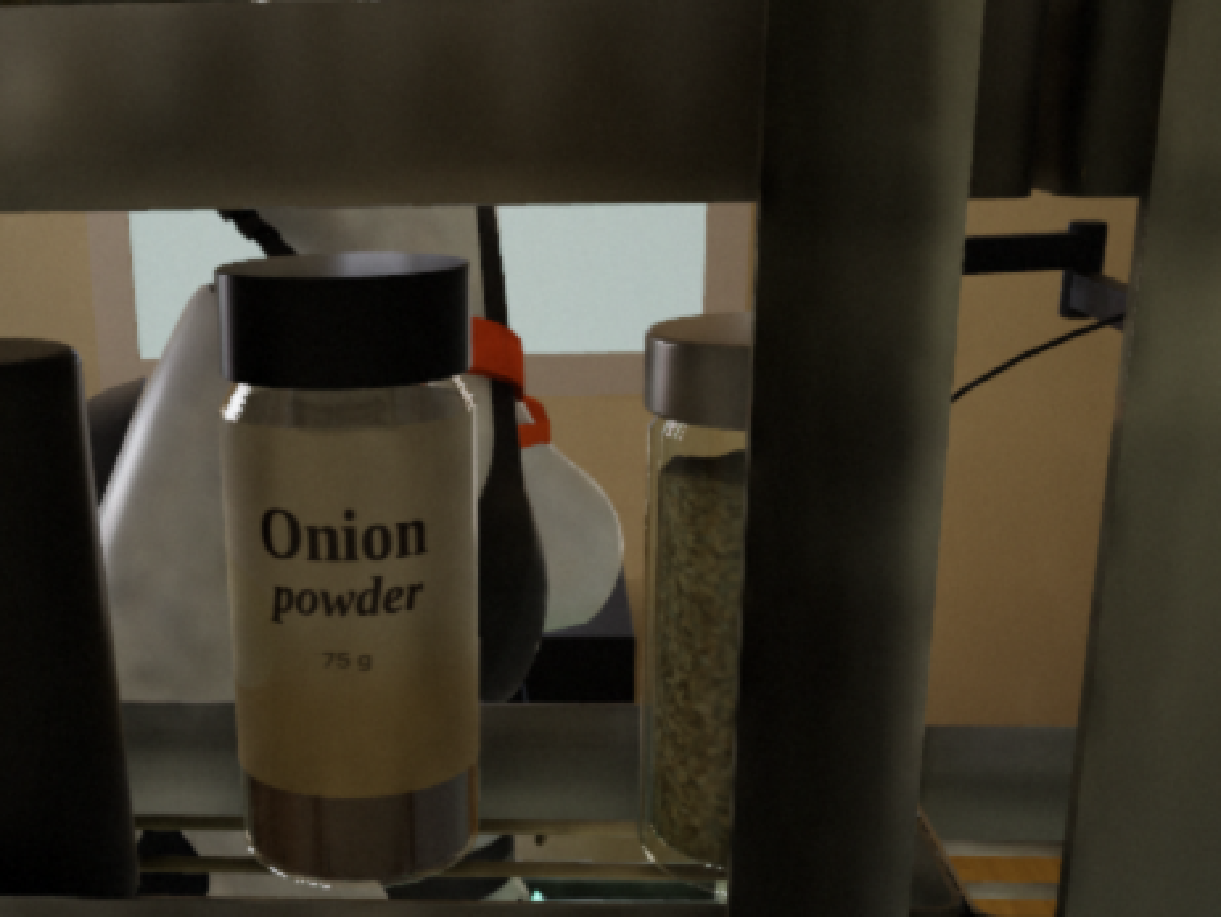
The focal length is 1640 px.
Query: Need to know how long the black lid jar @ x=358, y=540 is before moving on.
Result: 0.084 m.
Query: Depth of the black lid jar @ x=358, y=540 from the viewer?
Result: 0.258 m.
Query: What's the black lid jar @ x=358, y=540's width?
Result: 0.042 m.
